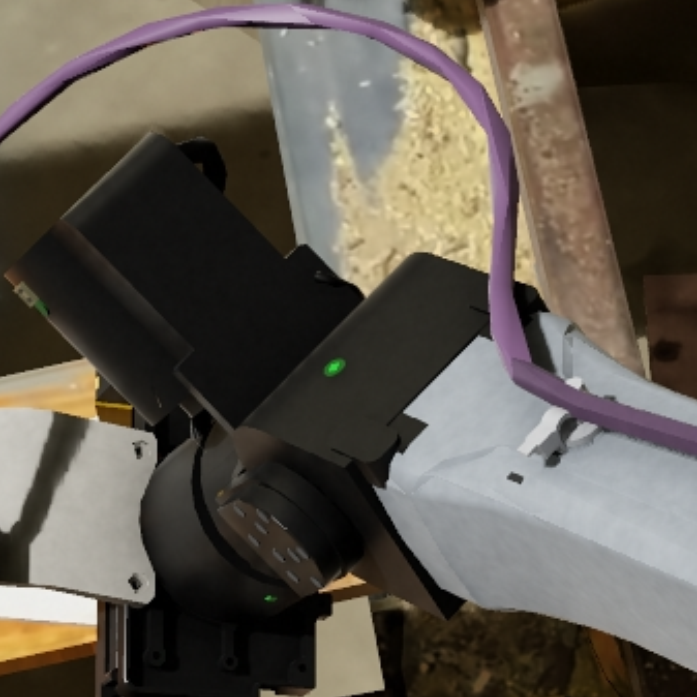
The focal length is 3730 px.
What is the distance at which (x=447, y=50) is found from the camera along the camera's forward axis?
1.39m

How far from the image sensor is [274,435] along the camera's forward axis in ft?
3.05

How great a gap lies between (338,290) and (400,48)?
7.3cm

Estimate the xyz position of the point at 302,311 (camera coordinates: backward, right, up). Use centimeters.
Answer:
(-98.9, -1.2, 1.0)

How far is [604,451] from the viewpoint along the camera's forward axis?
0.86 meters

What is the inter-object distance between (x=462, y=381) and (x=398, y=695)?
0.38 meters

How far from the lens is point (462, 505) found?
88.8 cm

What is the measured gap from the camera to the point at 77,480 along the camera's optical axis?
1.08 metres

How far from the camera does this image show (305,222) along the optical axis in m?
1.36

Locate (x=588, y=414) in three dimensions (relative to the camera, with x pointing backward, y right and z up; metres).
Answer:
(-0.862, 0.055, -0.015)

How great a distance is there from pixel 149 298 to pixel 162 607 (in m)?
0.14

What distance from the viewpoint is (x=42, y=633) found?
1271 millimetres

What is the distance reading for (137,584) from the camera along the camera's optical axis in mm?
1083

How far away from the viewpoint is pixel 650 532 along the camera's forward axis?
83.9cm

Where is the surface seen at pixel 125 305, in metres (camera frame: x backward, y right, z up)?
(-0.995, -0.059, 0.012)
